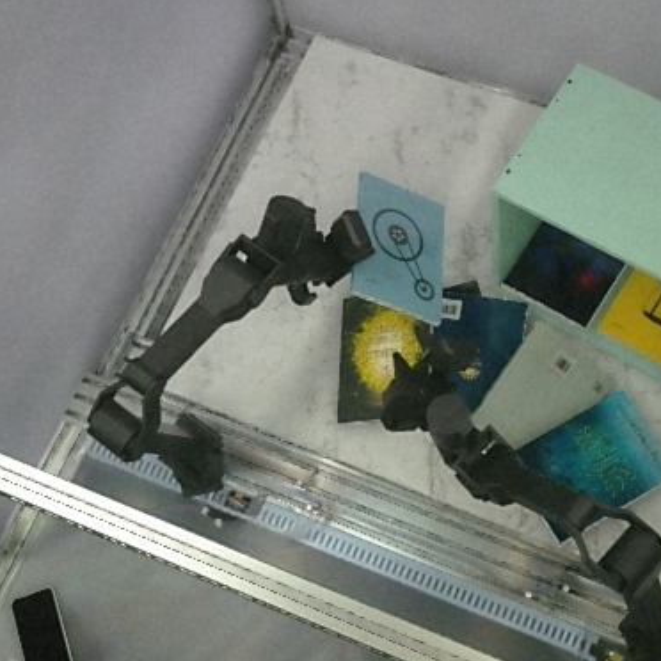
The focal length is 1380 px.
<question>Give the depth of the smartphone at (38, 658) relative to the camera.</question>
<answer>roughly 2.07 m</answer>
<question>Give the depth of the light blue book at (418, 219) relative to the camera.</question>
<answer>roughly 2.09 m</answer>
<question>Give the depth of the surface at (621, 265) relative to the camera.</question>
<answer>roughly 2.17 m</answer>
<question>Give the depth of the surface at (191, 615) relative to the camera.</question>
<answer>roughly 2.08 m</answer>
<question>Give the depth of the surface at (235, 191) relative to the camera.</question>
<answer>roughly 2.35 m</answer>
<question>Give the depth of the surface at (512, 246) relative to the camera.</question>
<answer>roughly 2.14 m</answer>
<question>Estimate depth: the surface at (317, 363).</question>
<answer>roughly 2.22 m</answer>
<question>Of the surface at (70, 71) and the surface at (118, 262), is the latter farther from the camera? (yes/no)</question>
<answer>yes</answer>
